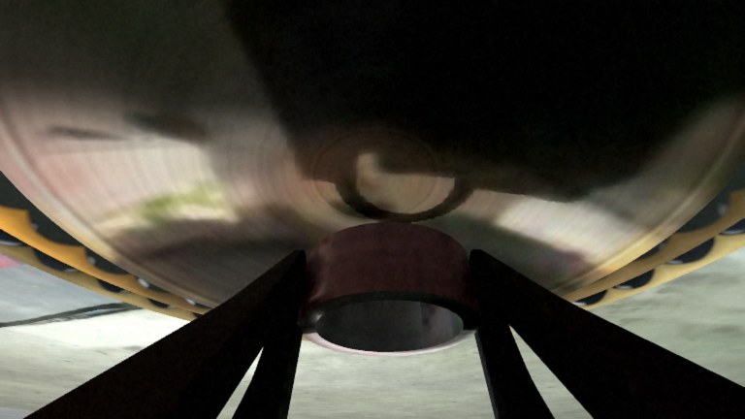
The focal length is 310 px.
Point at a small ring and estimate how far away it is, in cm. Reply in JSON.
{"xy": [400, 287], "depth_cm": 6.8}
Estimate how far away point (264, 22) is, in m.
0.070
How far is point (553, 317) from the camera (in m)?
0.053
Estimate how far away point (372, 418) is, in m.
0.875
